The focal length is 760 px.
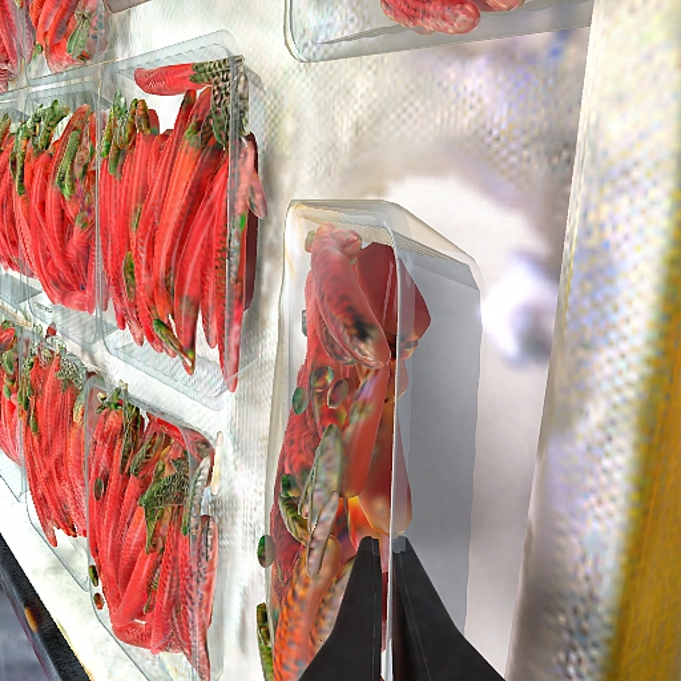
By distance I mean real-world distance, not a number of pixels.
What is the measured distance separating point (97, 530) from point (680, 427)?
0.301 m

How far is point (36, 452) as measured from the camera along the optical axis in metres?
0.434

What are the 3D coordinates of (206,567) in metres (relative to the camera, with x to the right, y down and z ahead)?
(-0.052, 0.088, 0.295)

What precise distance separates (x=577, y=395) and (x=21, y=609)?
1.860ft

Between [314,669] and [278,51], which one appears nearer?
[314,669]

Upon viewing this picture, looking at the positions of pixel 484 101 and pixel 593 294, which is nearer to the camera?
pixel 593 294

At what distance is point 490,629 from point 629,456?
83 mm

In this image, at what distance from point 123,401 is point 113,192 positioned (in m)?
0.098

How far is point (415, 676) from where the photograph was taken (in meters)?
0.101

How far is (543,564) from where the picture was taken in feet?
0.478

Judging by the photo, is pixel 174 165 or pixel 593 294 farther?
pixel 174 165

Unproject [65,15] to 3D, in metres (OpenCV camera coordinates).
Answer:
(-0.133, -0.158, 0.369)

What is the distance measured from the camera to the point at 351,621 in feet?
0.352

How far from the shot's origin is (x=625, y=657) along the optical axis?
0.138 metres

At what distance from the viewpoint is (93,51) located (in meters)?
0.372

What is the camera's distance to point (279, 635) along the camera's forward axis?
0.139m

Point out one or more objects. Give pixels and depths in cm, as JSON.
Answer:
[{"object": "chilies", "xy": [44, 381], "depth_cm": 42.8}]

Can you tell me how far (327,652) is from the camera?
101 mm
